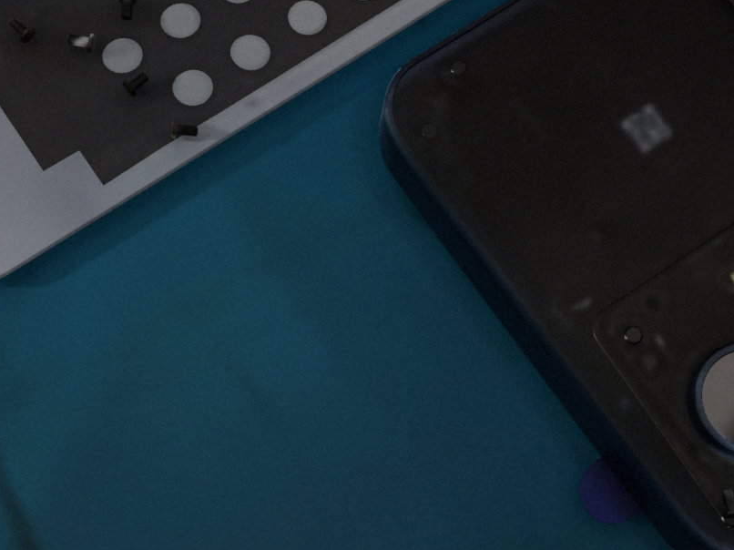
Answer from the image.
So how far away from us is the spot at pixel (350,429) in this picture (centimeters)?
17.3 centimeters

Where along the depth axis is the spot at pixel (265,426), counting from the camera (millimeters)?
172 millimeters

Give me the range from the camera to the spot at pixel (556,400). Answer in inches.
6.9 inches

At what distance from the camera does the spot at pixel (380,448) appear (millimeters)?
172 millimeters

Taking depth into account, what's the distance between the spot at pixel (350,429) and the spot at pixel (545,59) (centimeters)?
5.3 centimeters

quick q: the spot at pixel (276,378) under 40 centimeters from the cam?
yes

